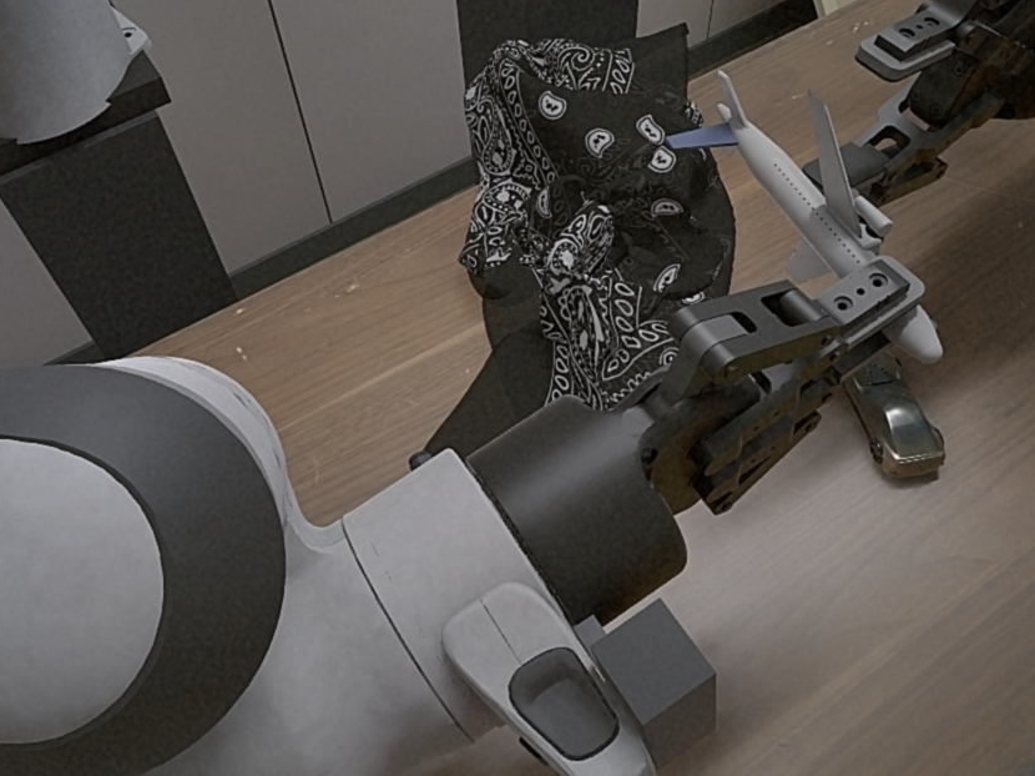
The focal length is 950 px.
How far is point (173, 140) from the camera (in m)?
1.49
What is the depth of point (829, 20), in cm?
77.2
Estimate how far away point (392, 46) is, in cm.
159.8
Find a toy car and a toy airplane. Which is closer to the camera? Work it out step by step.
Toy car: at (894, 427), depth ≈ 51.8 cm
Toy airplane: at (842, 232), depth ≈ 37.4 cm
Comparison: 37.4 < 51.8
Answer: toy airplane
